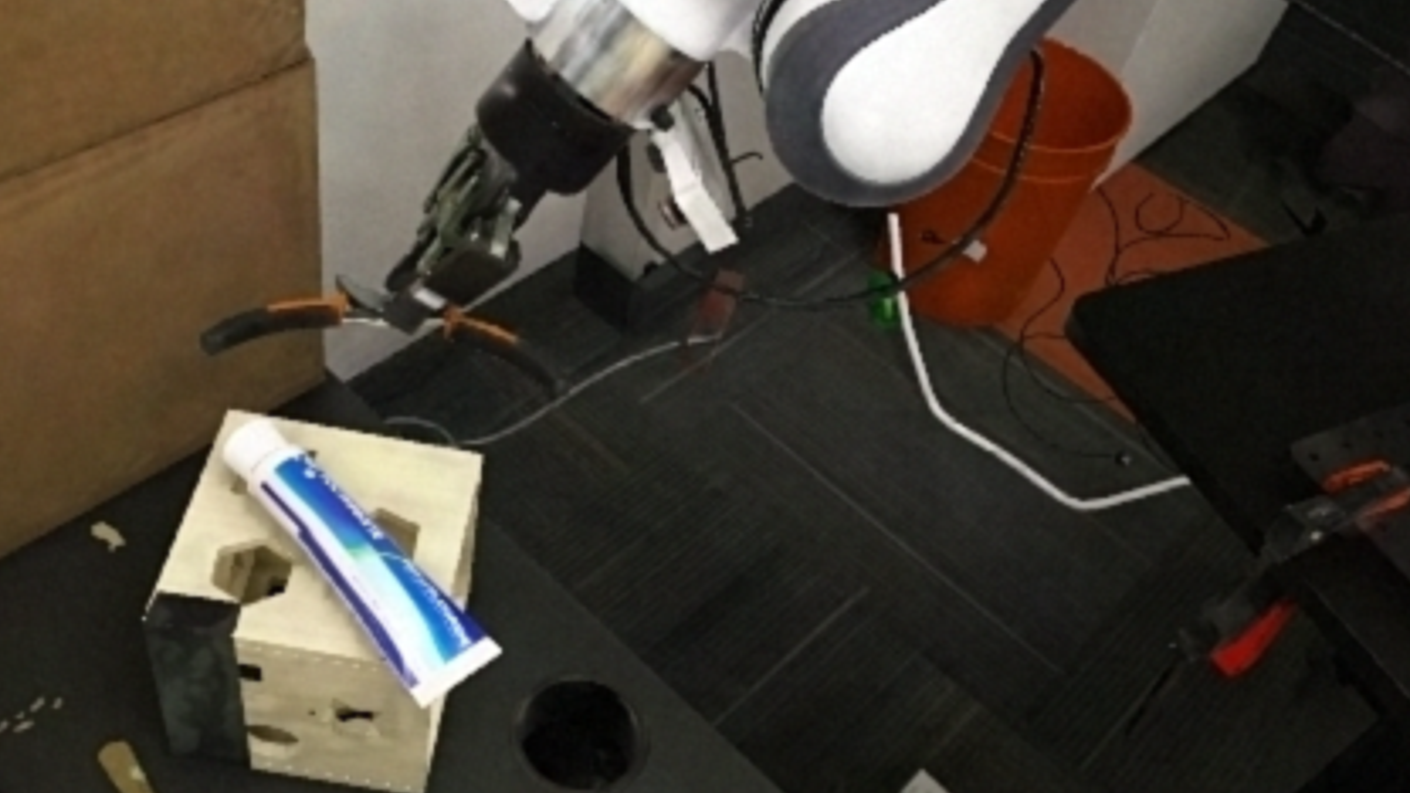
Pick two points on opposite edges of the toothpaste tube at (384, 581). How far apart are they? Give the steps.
Actual size ≈ 15.1 cm
Opposite edges: (278, 448), (463, 680)
Apparent size = √((463 - 278)² + (680 - 448)²) = 297 px
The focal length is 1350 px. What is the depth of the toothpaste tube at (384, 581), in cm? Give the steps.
Depth = focal length × actual size / apparent size = 1350 × 15.1 / 297 = 68.6 cm
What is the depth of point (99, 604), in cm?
80.6
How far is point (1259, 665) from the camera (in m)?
1.821
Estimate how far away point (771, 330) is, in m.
2.118
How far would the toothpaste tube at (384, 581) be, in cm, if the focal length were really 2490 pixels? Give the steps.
Depth = focal length × actual size / apparent size = 2490 × 15.1 / 297 = 126.6 cm
